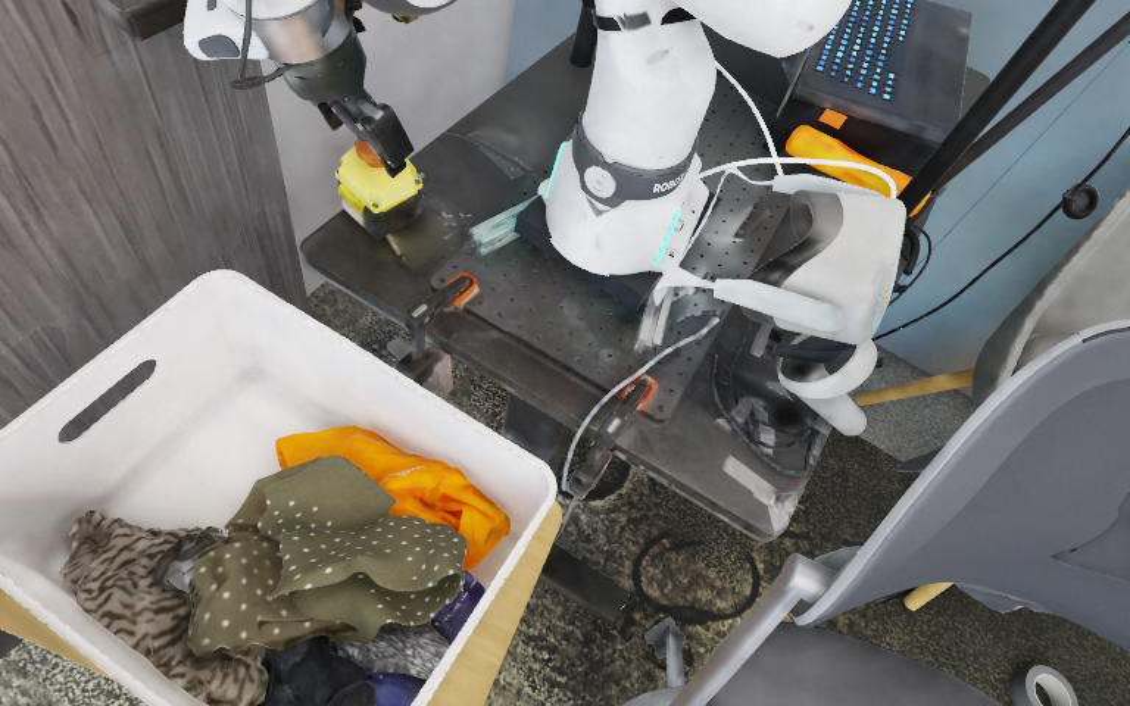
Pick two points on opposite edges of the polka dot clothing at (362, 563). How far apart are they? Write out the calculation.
Real size ~ 17.9 cm
Opposite edges: (266, 502), (437, 611)
Size in pixels = sqrt((437 - 266)**2 + (611 - 502)**2) = 203 px
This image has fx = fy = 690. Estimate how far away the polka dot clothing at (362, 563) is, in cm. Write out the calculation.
Distance from the camera = focal length * real size / size in pixels = 690 * 17.9 / 203 = 60.8 cm
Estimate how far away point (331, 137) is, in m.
1.373
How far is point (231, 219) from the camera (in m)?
0.965
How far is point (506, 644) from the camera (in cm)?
65.7
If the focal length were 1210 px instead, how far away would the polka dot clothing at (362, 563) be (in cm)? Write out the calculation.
Distance from the camera = focal length * real size / size in pixels = 1210 * 17.9 / 203 = 106.7 cm
